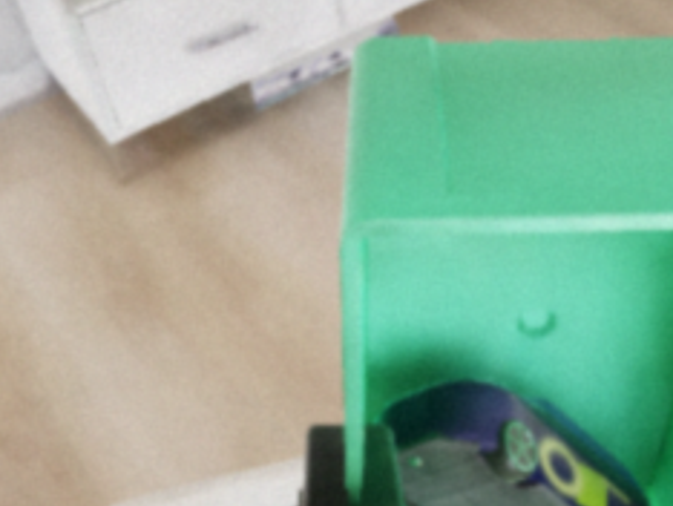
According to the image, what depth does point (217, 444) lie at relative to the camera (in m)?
1.56

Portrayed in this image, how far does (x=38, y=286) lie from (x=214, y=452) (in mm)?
547

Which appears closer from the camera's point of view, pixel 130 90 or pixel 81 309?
pixel 81 309

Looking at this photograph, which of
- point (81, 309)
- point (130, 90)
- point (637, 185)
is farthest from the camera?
point (130, 90)

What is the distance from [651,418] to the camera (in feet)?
0.72

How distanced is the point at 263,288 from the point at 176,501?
4.654ft

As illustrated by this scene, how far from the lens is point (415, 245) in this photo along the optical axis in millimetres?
189

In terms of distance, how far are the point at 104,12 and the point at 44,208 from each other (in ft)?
1.41

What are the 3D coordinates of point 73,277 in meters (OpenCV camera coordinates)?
(-0.490, 0.046, 1.881)

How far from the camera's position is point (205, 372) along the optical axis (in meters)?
1.67

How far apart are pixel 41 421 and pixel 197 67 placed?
77.0cm

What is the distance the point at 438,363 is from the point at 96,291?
170.1 centimetres

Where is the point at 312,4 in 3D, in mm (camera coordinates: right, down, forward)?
(-51, -509, 2082)

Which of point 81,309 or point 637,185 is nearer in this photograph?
point 637,185

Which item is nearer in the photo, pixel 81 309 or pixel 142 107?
pixel 81 309

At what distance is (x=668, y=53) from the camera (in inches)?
6.37

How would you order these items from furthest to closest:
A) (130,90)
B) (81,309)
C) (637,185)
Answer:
(130,90) > (81,309) > (637,185)

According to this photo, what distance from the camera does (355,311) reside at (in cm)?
12.4

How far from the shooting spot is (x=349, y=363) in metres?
0.13

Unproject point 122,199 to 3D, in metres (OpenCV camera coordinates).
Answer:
(-0.429, -0.106, 2.024)

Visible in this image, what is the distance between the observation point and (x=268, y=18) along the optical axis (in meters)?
2.04

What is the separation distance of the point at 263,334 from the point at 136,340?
22.3cm

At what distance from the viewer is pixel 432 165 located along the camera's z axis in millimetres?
128
